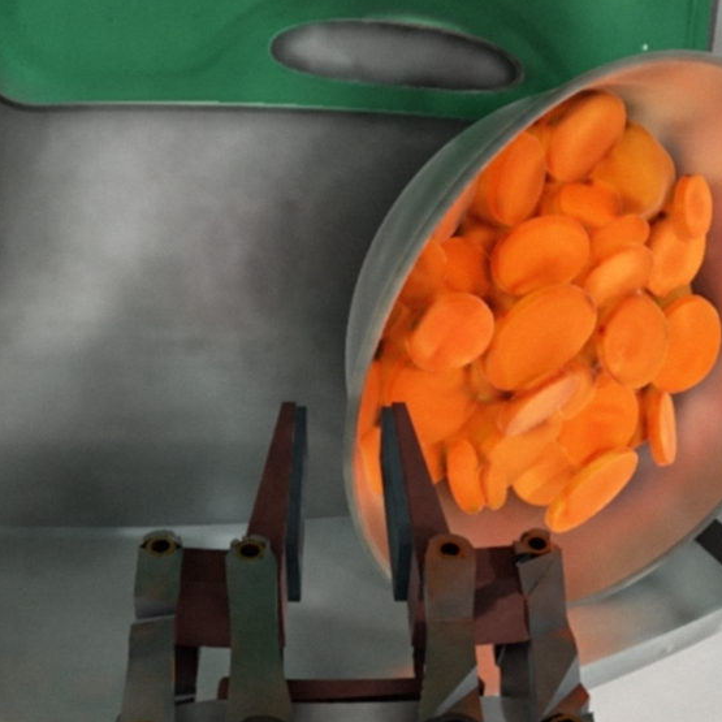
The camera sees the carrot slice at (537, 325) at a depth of 22 cm.
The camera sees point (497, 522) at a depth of 30 cm.
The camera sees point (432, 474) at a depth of 26 cm.
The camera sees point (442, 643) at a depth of 11 cm.
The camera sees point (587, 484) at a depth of 26 cm.
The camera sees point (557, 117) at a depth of 20 cm.
